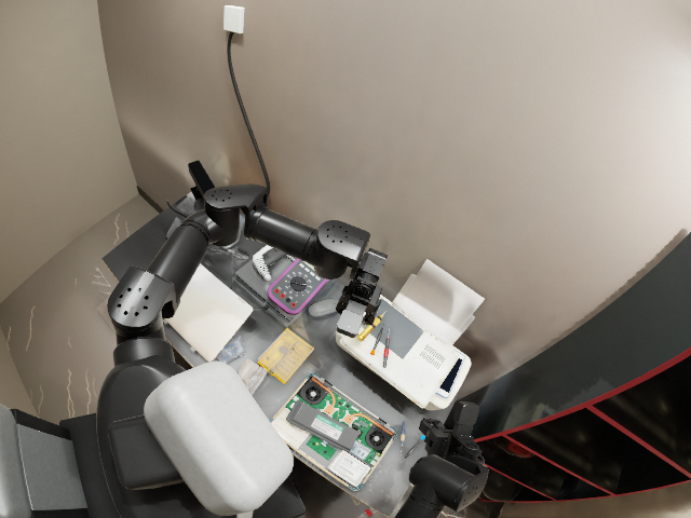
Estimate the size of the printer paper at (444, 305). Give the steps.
True span ≈ 21.0 cm
Opposite edges: (411, 282), (466, 321)
Span in the image = √((466 − 411)² + (321 − 282)²) = 67 px
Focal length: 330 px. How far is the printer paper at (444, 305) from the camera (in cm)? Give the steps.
Distance = focal length × true span ÷ span in the image = 330 × 21.0 ÷ 67 = 103.4 cm
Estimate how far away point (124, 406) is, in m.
0.33
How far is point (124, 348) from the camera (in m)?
0.40
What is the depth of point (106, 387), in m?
0.34
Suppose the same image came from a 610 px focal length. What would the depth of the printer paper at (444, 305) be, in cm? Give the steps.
Distance = focal length × true span ÷ span in the image = 610 × 21.0 ÷ 67 = 191.2 cm
